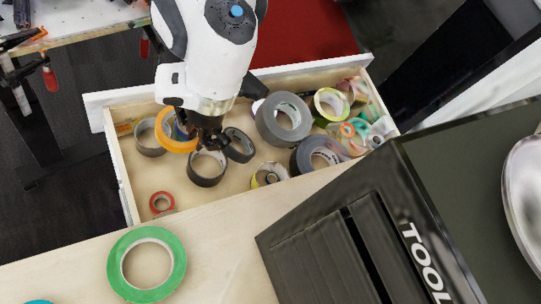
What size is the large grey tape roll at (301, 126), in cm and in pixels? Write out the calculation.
Actual size: about 14.8 cm
Opposite edges: (263, 139), (302, 100)
Size in the image = sqrt((302 - 263)^2 + (139 - 100)^2) = 55 px
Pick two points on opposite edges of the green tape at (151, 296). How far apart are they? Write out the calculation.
Actual size: about 11.9 cm
Opposite edges: (106, 264), (186, 264)
Size in the image = 186 - 106 = 80 px
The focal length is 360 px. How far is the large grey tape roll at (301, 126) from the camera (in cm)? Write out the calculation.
Depth = focal length * actual size / size in the image = 360 * 14.8 / 55 = 96.9 cm
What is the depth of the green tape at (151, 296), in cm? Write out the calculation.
Depth = focal length * actual size / size in the image = 360 * 11.9 / 80 = 53.5 cm
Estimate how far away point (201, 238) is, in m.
0.628
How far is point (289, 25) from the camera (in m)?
2.151
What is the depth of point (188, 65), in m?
0.530
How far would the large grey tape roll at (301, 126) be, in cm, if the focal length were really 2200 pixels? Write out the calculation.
Depth = focal length * actual size / size in the image = 2200 * 14.8 / 55 = 592.0 cm
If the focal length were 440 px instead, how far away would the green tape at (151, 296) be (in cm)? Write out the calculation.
Depth = focal length * actual size / size in the image = 440 * 11.9 / 80 = 65.5 cm
